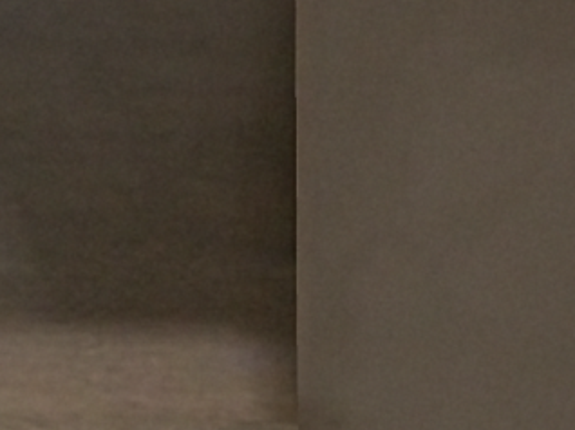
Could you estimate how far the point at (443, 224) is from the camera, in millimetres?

approx. 65 mm

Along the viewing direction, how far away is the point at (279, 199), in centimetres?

approx. 9.4 cm

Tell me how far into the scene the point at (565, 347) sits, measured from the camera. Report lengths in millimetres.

approx. 69 mm

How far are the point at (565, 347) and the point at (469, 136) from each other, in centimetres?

approx. 1.6 cm

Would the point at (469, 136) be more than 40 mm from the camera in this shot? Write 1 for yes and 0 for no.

1

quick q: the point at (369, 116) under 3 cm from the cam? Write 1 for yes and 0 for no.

0

